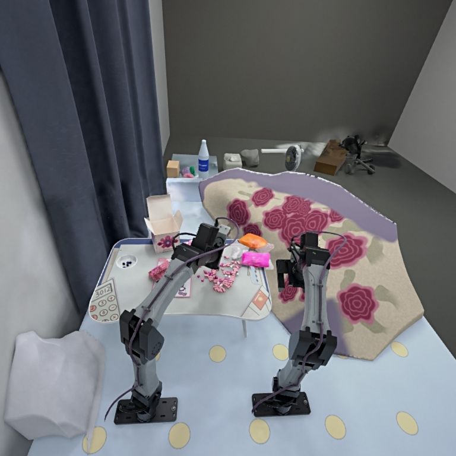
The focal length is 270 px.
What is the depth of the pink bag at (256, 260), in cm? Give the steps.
Physical size ~ 12.1 cm
Edges: (241, 259), (270, 261)
Size in pixels = sqrt((270 - 241)**2 + (261 - 259)**2) = 29 px
Distance = focal length * physical size / size in pixels = 270 * 12.1 / 29 = 112.7 cm
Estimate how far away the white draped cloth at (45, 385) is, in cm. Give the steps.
Physical size ~ 30.0 cm
Edges: (8, 379), (100, 395)
Size in pixels = sqrt((100 - 8)**2 + (395 - 379)**2) = 93 px
Distance = focal length * physical size / size in pixels = 270 * 30.0 / 93 = 87.1 cm
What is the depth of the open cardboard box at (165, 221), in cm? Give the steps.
Physical size ~ 15.2 cm
Edges: (147, 228), (182, 216)
Size in pixels = sqrt((182 - 147)**2 + (228 - 216)**2) = 37 px
Distance = focal length * physical size / size in pixels = 270 * 15.2 / 37 = 110.9 cm
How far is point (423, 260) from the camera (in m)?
2.108
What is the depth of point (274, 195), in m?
1.657
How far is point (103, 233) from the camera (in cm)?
108.0
